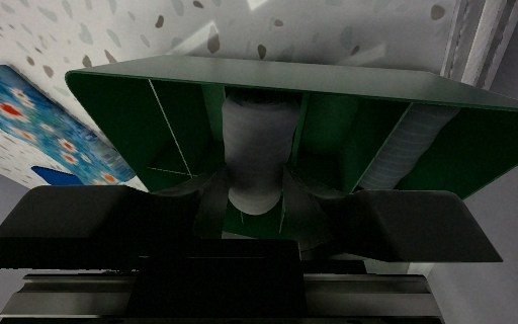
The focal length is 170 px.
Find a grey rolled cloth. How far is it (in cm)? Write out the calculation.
Pixel: (254, 166)
Endpoints: (224, 151), (291, 151)
Size in pixels = 291 - 224 = 67 px
True size ~ 5.1 cm
Distance from the camera = focal length * true size / size in pixels = 170 * 5.1 / 67 = 12.9 cm
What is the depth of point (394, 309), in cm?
3.0
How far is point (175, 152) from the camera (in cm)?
23.1
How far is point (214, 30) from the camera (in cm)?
15.8
